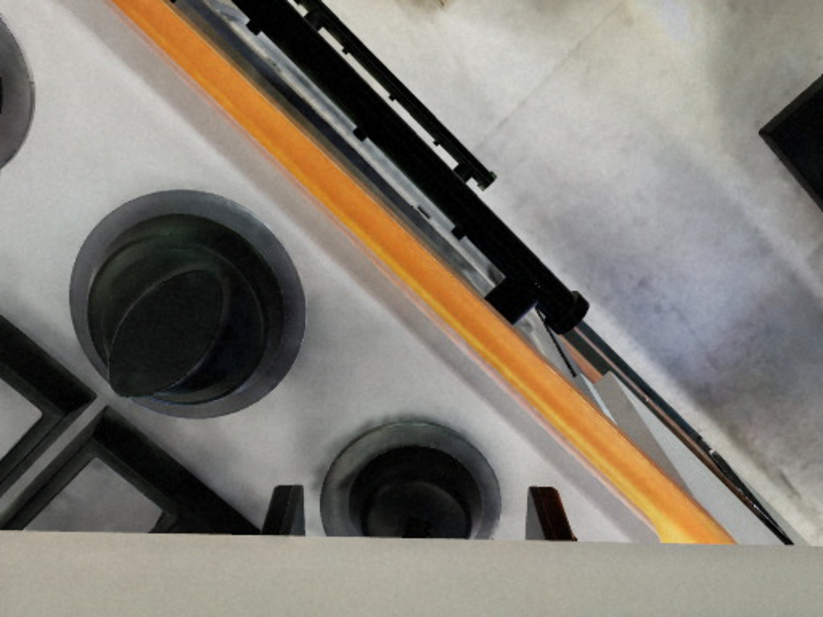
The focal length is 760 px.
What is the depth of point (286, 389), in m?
0.202
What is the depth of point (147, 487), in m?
0.196
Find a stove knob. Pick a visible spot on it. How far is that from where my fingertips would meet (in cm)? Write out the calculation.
Where the fingertips would meet: at (414, 506), depth: about 20.4 cm
Stove knob: at (151, 286), depth: about 17.3 cm
Forward = object depth - fingertip depth = 17.3 - 20.4 = -3.1 cm
Right of the fingertips: about -6.0 cm
Down from the fingertips: about -5.8 cm
Distance = sqrt(forward^2 + right^2 + down^2) = sqrt((-3.1)^2 + (-6.0)^2 + (-5.8)^2) = 8.9 cm
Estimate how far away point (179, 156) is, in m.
0.185
